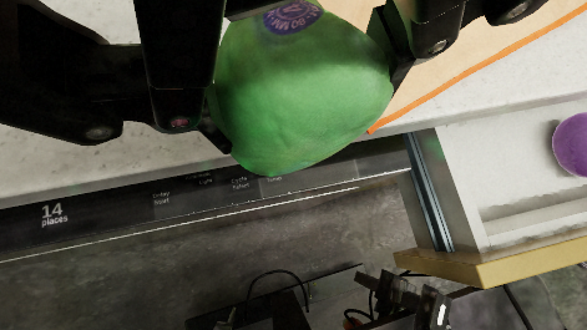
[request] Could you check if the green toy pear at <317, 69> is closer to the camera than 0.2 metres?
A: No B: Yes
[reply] B
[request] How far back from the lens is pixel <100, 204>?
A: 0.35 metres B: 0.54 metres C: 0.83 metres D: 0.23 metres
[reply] D
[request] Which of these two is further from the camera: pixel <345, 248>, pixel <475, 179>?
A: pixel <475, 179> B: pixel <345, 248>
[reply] B
